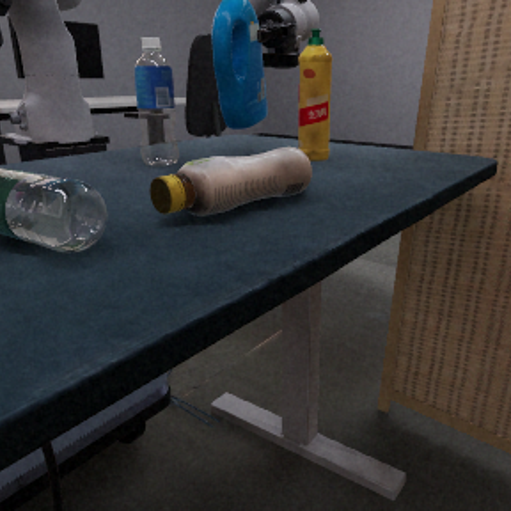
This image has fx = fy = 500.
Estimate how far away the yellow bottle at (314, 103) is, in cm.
88.3
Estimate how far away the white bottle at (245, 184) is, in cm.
58.5
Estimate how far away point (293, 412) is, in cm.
124.6
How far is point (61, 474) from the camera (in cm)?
101.7
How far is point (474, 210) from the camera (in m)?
1.117
